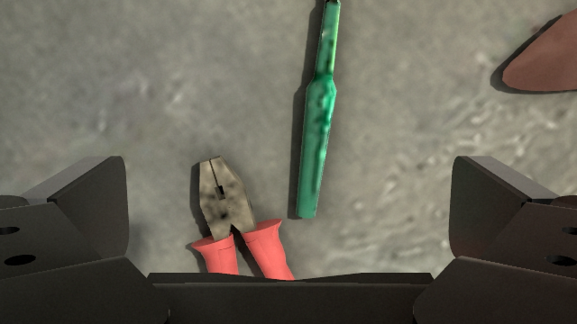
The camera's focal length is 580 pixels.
Q1. According to the camera on the gripper, do we move up or down to point at the red handled pliers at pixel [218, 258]?
A1. down

Q2. Give the two-axis move, ignoring depth, that centers the gripper on the spot at pixel [280, 273]. Measure in centimetres. Round it.
A2. 0 centimetres to the left / 9 centimetres down

Q3. After going 30 centimetres forward, am I still short of the red handled pliers?
A3. no

